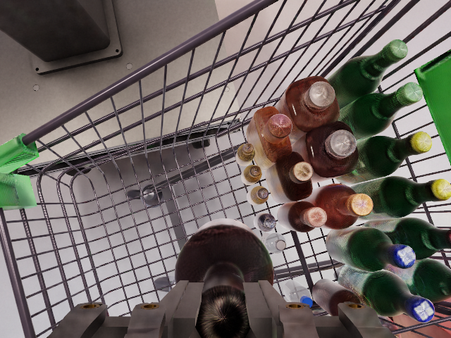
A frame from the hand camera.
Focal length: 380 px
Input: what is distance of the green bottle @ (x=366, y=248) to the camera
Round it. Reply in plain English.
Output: Around 52 cm.
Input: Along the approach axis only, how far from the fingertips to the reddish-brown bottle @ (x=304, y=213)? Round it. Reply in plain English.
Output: About 33 cm.
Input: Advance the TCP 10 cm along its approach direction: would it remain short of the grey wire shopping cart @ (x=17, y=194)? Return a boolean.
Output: True
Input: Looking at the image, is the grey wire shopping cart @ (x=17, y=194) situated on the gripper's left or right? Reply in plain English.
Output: Left for the grey wire shopping cart @ (x=17, y=194).
